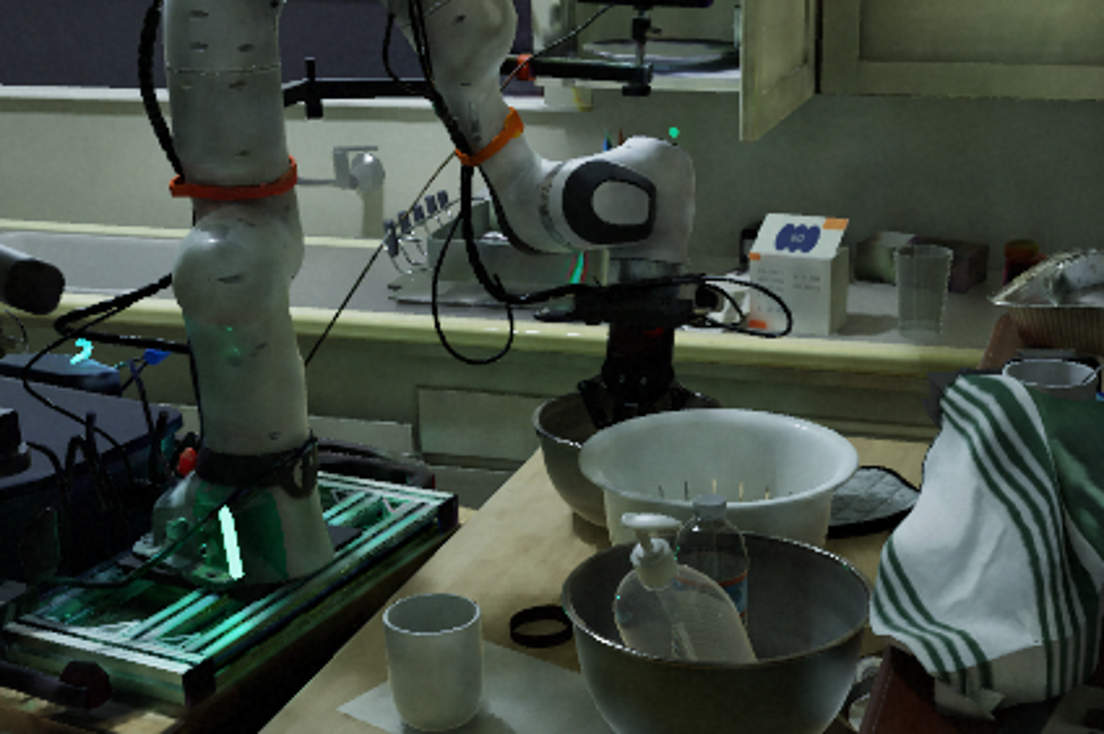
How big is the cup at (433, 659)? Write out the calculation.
True span ~ 12.1 cm
Opposite edges: (430, 593), (438, 731)
Span in the image = sqrt((438 - 430)**2 + (731 - 593)**2) = 138 px
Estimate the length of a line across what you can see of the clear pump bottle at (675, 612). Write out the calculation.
True span ~ 9.4 cm
Opposite edges: (615, 612), (739, 612)
Span in the image = 739 - 615 = 124 px
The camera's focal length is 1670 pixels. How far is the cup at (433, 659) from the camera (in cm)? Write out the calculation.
Depth = focal length * true span / span in the image = 1670 * 12.1 / 138 = 146.4 cm
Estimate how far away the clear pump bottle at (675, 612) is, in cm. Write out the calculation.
Depth = focal length * true span / span in the image = 1670 * 9.4 / 124 = 126.6 cm
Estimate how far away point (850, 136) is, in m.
2.864
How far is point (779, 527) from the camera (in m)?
1.520
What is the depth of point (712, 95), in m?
2.905
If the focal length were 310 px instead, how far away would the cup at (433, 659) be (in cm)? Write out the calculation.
Depth = focal length * true span / span in the image = 310 * 12.1 / 138 = 27.2 cm
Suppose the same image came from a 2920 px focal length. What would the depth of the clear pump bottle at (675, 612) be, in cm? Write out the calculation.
Depth = focal length * true span / span in the image = 2920 * 9.4 / 124 = 221.4 cm
